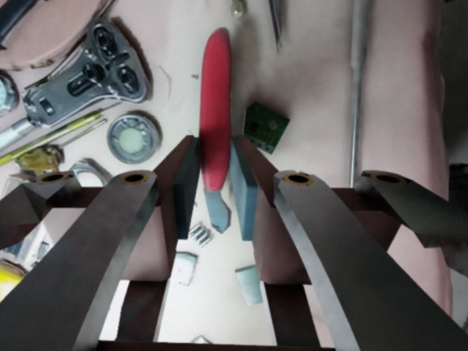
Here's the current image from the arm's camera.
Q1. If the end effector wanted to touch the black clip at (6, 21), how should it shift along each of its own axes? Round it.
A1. left 12cm, up 7cm, forward 4cm

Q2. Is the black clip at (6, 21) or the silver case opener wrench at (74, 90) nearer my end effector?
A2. the silver case opener wrench

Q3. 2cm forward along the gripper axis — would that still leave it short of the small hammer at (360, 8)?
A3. yes

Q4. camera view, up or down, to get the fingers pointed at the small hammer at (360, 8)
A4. up

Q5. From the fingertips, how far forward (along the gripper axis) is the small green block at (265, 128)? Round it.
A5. 2cm

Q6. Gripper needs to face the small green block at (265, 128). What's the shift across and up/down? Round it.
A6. right 3cm, up 1cm

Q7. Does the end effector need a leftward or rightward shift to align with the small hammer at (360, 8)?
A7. right

